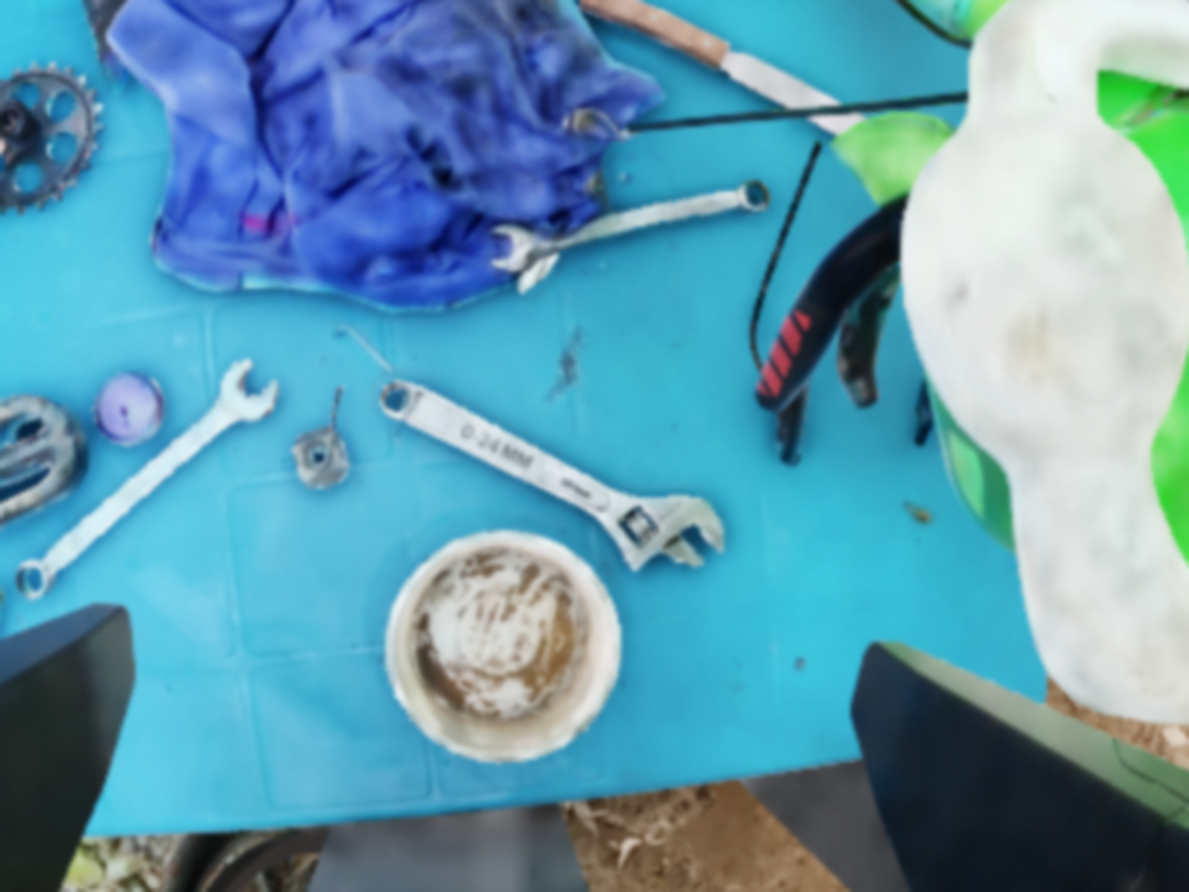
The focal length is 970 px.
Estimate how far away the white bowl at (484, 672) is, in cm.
45.8
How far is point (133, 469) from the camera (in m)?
0.494
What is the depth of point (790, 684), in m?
0.506
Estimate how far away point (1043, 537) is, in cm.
17.7
